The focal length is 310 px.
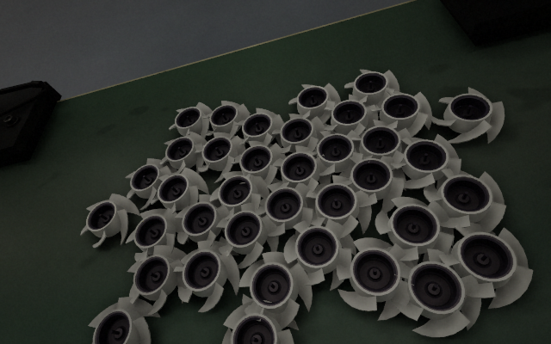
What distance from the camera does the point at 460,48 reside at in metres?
0.257

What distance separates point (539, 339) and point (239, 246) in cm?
15.6

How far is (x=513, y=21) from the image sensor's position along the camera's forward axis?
0.764ft

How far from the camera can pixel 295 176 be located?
0.217 m

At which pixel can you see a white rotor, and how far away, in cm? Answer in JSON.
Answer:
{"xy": [177, 192], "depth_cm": 23.4}

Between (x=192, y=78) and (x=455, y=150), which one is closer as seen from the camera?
(x=455, y=150)

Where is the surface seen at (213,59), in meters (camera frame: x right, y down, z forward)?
(-0.068, -0.122, 0.338)

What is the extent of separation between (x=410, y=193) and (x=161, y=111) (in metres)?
0.242

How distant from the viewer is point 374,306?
15.6 centimetres

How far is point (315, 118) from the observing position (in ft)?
0.767

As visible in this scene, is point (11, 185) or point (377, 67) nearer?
point (377, 67)

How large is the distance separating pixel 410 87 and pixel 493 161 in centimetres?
8.5

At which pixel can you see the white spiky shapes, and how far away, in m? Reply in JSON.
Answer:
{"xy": [363, 275], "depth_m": 0.171}

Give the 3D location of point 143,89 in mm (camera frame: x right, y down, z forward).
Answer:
(-145, -90, 340)

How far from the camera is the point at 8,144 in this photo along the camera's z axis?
0.983 feet

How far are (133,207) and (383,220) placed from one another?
0.611 ft

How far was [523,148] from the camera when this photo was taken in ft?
0.647

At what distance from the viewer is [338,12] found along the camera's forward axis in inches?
62.51

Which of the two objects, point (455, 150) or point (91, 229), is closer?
point (455, 150)
